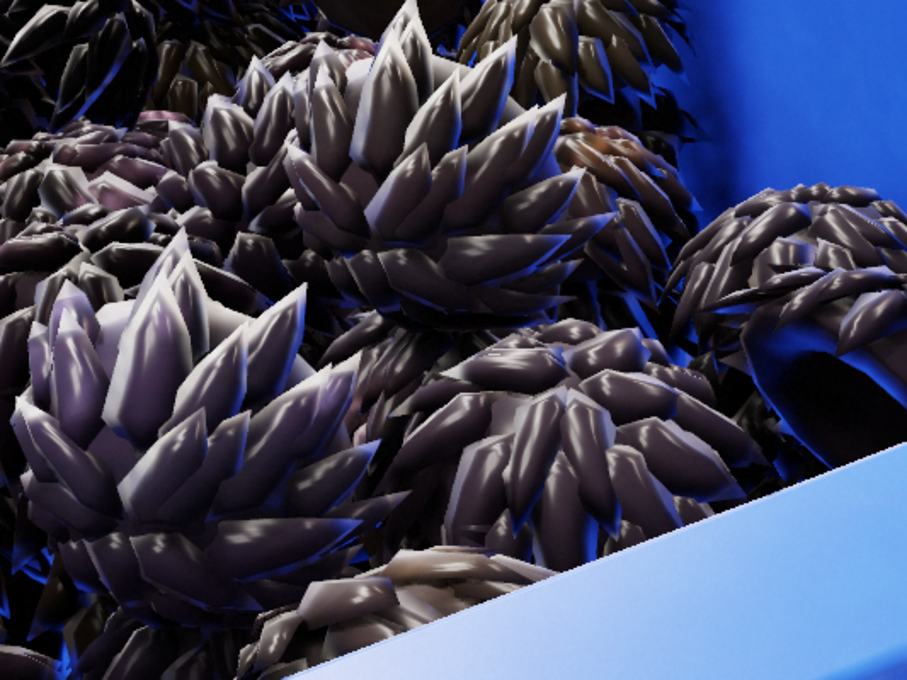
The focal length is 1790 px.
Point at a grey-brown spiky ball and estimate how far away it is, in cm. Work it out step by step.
Pixel: (433, 184)
Opposite edges: (379, 42), (506, 329)
Apparent size = sqrt((506 - 379)^2 + (329 - 42)^2) = 314 px
Physical size ≈ 6.0 cm
Depth = focal length * physical size / apparent size = 1790 * 6.0 / 314 = 34.2 cm
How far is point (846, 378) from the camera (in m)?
0.335
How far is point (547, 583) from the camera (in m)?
0.162
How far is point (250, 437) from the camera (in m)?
0.263
